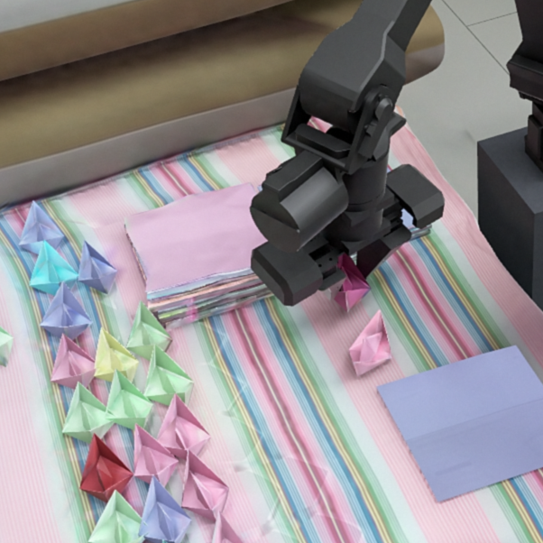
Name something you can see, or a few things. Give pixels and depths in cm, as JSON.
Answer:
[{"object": "lavender paper boat", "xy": [68, 318], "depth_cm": 124.3}, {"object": "green paper boat", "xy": [129, 414], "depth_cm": 115.1}, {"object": "pink paper boat", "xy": [198, 487], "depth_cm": 106.2}, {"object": "teal paper boat", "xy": [50, 282], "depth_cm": 130.0}, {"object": "lavender paper square", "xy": [473, 418], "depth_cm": 111.2}]

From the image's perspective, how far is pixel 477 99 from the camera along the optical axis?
2.221 m

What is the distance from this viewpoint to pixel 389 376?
1.163 meters

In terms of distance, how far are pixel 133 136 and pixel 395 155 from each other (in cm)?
29.3

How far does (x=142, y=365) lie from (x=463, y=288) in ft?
1.060

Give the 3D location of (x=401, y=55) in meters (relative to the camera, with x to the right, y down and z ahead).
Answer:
(0.106, -0.176, 1.024)

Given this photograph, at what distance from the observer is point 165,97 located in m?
1.374

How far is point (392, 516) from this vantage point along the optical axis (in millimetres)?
1048

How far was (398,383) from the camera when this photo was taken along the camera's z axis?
115.1 cm

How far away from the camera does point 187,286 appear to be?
4.052 feet

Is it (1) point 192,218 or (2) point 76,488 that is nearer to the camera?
(2) point 76,488

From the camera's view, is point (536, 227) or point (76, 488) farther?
point (536, 227)

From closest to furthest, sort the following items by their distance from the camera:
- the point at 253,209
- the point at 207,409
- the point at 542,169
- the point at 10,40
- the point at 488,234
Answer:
the point at 253,209
the point at 207,409
the point at 10,40
the point at 542,169
the point at 488,234

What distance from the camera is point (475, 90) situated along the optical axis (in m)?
2.242

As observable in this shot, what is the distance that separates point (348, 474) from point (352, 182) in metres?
0.252

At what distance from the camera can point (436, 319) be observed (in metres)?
1.211

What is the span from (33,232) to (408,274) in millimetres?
412

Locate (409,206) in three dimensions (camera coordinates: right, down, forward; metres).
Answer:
(0.127, -0.060, 1.152)
